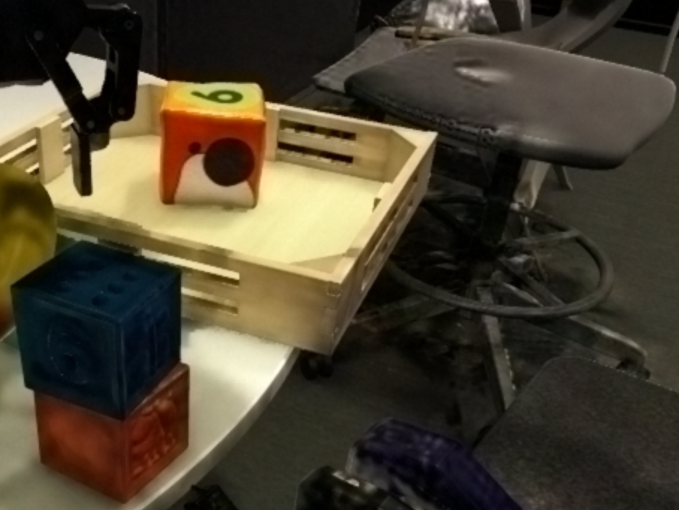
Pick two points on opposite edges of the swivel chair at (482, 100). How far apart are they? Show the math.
True span ≈ 51.6 cm
Opposite edges: (347, 76), (657, 131)
Span in the image = √((657 − 347)² + (131 − 76)²) = 315 px
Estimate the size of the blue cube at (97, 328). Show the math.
True span ≈ 8.5 cm
Opposite edges: (11, 303), (180, 353)
Span in the image = √((180 − 11)² + (353 − 303)²) = 176 px
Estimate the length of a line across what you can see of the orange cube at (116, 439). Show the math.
True span ≈ 7.5 cm
Opposite edges: (40, 454), (188, 426)
Span in the image = √((188 − 40)² + (454 − 426)²) = 151 px
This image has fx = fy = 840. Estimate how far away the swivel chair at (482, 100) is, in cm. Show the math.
Depth = focal length × true span ÷ span in the image = 840 × 51.6 ÷ 315 = 137.6 cm
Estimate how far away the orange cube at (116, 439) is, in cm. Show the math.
Depth = focal length × true span ÷ span in the image = 840 × 7.5 ÷ 151 = 41.7 cm
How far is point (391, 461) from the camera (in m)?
0.29
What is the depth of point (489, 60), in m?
1.54
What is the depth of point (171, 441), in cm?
42.4
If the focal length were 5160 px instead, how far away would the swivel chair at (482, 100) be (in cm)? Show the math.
Depth = focal length × true span ÷ span in the image = 5160 × 51.6 ÷ 315 = 845.3 cm
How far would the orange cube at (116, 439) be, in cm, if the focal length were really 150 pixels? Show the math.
Depth = focal length × true span ÷ span in the image = 150 × 7.5 ÷ 151 = 7.5 cm
